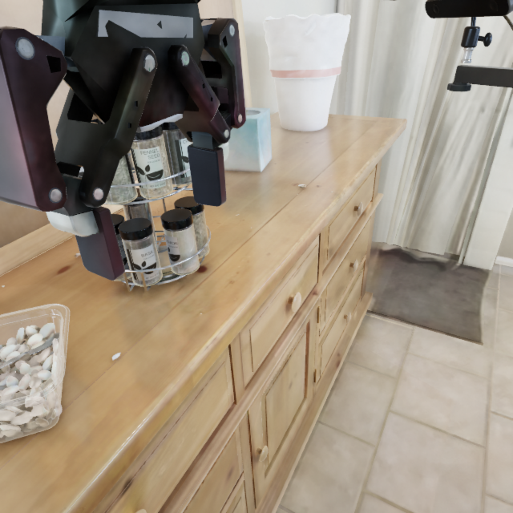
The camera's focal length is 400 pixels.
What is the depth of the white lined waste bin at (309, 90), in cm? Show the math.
Real size ≈ 32.3 cm
Edge pixels: (306, 17), (311, 131)
Size in pixels = √((311 - 306)² + (131 - 17)²) = 114 px
Depth = focal length × real size / size in pixels = 400 × 32.3 / 114 = 113.3 cm
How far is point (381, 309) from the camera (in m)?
1.844
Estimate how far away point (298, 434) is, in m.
1.212
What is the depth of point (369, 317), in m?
1.821
